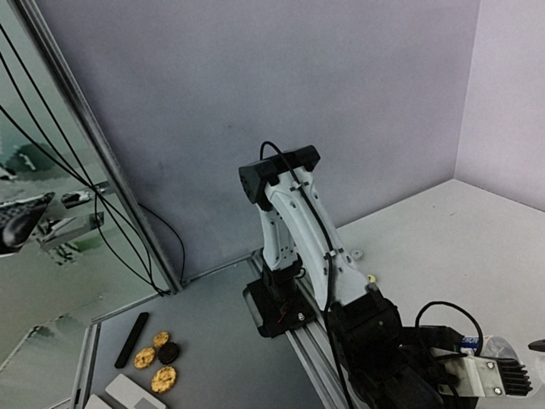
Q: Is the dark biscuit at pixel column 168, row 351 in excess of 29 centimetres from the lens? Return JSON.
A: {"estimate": true}
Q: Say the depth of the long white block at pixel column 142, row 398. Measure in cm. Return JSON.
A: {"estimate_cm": 54.7}
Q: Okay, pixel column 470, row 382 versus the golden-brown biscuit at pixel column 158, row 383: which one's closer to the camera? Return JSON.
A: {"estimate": "pixel column 470, row 382"}
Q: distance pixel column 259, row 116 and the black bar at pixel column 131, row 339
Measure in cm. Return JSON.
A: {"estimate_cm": 63.0}
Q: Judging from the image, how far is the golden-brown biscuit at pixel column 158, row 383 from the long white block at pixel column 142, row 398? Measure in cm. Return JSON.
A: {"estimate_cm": 3.6}
